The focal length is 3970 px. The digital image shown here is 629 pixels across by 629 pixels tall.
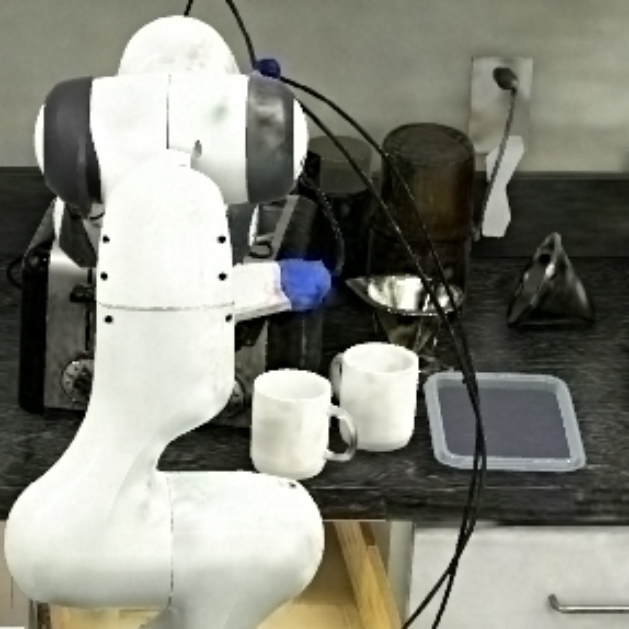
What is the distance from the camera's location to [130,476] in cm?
313.5

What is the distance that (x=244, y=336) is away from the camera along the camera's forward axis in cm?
385.0

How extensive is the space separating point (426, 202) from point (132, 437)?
1.188 metres

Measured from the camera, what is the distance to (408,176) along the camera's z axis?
13.999 feet

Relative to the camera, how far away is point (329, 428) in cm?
408.5

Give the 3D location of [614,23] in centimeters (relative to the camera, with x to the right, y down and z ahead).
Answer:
(33.7, -32.7, 446.6)

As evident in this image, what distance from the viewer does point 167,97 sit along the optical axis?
3.201 meters

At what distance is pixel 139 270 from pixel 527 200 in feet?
4.746

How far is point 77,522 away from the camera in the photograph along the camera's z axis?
10.295ft

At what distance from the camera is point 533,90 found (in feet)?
14.720

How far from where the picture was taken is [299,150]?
10.543 feet

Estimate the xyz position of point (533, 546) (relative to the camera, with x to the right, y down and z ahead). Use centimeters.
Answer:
(22.2, 23.6, 402.4)

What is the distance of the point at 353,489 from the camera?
3964mm

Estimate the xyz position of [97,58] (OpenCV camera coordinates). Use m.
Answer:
(-0.240, -0.283, 4.408)
